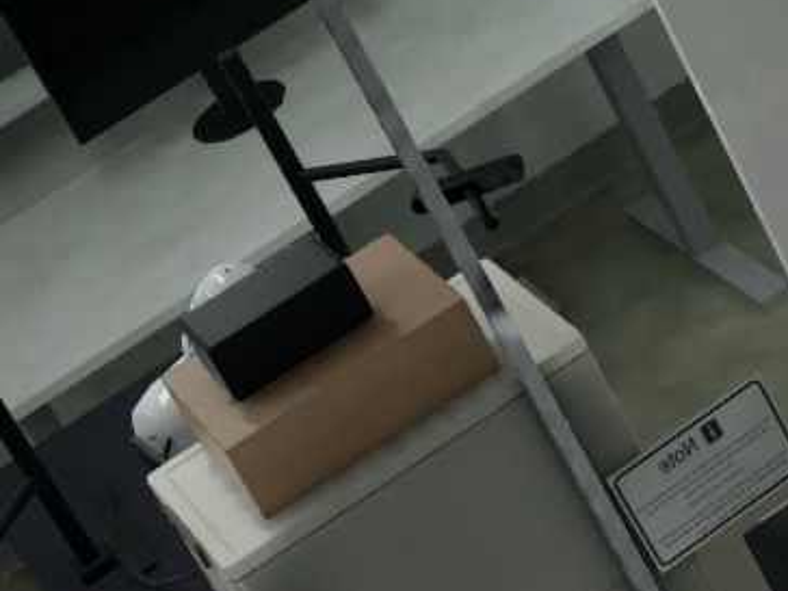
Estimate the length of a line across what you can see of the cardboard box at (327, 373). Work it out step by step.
Physical size ~ 32.3 cm
Endpoints: (207, 452), (456, 290)
Size in the image = sqrt((456 - 207)**2 + (452 - 290)**2) = 297 px
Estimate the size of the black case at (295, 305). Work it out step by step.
Physical size ~ 19.1 cm
Endpoints: (203, 364), (350, 270)
Size in the image = sqrt((350 - 203)**2 + (364 - 270)**2) = 174 px
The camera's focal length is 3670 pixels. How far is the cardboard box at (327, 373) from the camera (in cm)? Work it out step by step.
Depth = focal length * physical size / size in the image = 3670 * 32.3 / 297 = 399.1 cm
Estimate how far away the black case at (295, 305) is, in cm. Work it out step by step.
Depth = focal length * physical size / size in the image = 3670 * 19.1 / 174 = 402.9 cm
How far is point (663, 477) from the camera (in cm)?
407.8
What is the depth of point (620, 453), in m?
4.07
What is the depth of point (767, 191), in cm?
430.4
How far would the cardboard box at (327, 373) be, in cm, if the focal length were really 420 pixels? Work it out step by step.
Depth = focal length * physical size / size in the image = 420 * 32.3 / 297 = 45.7 cm
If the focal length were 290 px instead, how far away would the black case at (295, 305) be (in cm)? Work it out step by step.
Depth = focal length * physical size / size in the image = 290 * 19.1 / 174 = 31.8 cm
